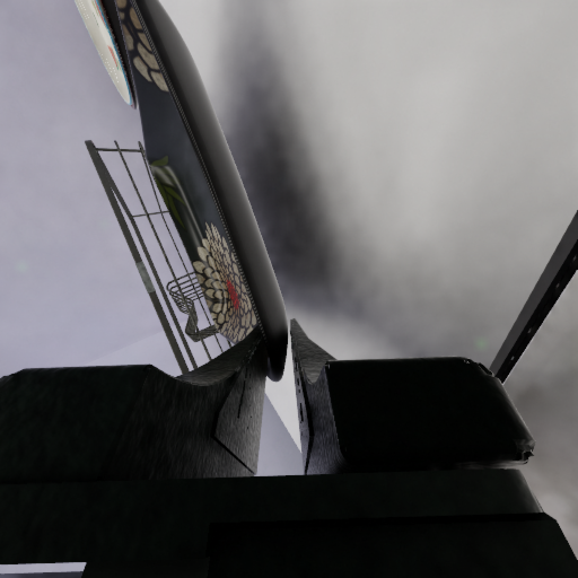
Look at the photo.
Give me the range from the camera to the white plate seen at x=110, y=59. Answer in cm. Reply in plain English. The white plate seen at x=110, y=59 appears at a camera distance of 42.1 centimeters.
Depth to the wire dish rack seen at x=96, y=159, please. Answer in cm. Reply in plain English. The wire dish rack seen at x=96, y=159 appears at a camera distance of 33.8 centimeters.
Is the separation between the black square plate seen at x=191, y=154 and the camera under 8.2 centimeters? no
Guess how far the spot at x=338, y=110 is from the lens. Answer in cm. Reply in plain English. The spot at x=338, y=110 has a depth from the camera of 10.2 centimeters.
